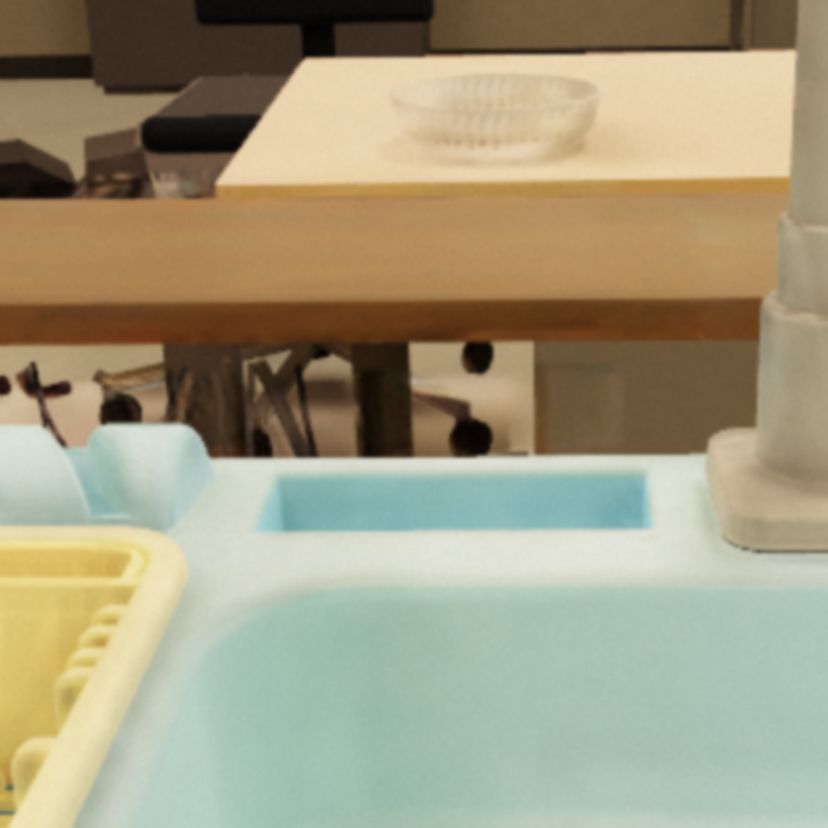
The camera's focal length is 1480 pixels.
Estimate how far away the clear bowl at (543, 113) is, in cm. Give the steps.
Real span ≈ 16.2 cm
Edge pixels: (394, 117), (595, 117)
Span in pixels = 595 - 394 = 201 px
Distance from the camera = focal length × real span / span in pixels = 1480 × 16.2 / 201 = 119.3 cm
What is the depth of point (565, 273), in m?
0.485
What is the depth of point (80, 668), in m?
0.272
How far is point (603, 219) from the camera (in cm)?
55.0
